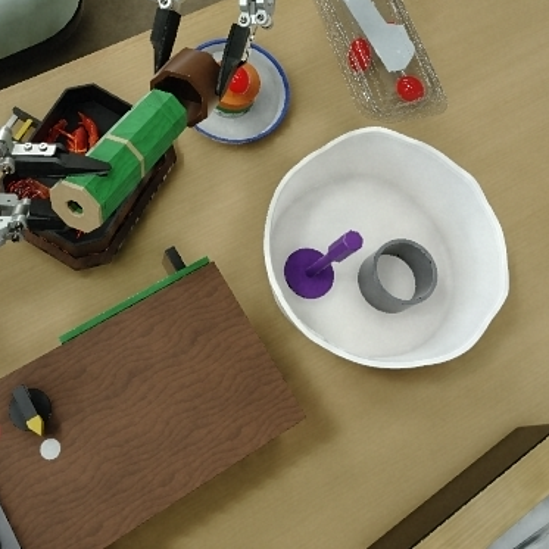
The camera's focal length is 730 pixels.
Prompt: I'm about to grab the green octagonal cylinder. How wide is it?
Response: Probably around 0.039 m.

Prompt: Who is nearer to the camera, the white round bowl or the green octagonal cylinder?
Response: The nearer one is the green octagonal cylinder.

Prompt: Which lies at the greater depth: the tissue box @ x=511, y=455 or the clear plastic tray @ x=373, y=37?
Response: The clear plastic tray sits farther back.

